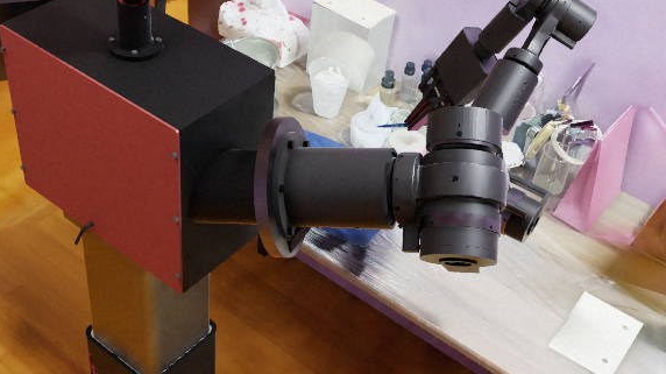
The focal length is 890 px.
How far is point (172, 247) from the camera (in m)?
1.095
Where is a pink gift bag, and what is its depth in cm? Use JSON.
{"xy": [583, 200], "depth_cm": 169.1}
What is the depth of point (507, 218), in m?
1.270
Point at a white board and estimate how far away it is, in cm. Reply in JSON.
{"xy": [602, 346], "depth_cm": 148.0}
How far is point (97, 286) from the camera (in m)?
1.323
